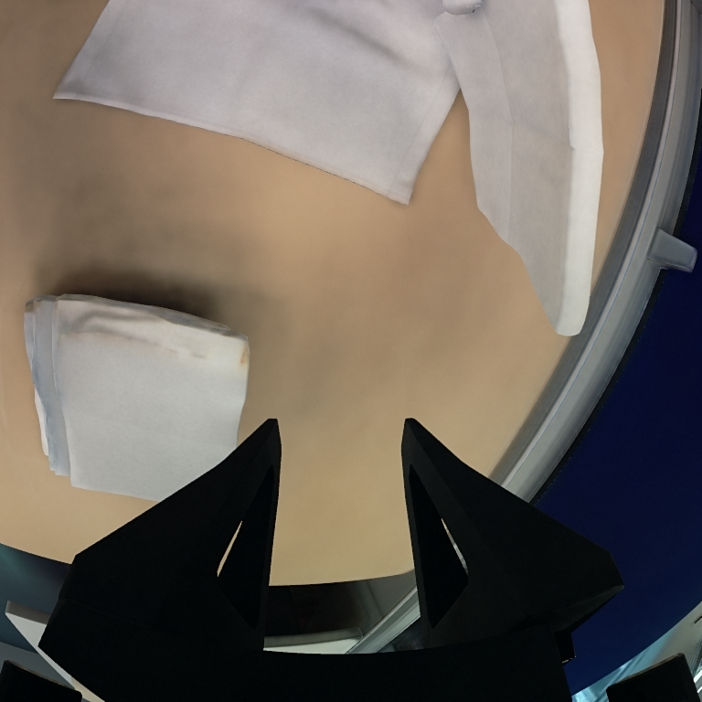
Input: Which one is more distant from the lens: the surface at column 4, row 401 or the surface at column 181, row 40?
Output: Probably the surface at column 4, row 401.
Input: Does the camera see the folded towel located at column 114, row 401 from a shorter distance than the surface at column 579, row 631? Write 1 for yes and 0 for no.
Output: 1
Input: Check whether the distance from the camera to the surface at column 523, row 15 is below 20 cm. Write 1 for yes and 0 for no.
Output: 1
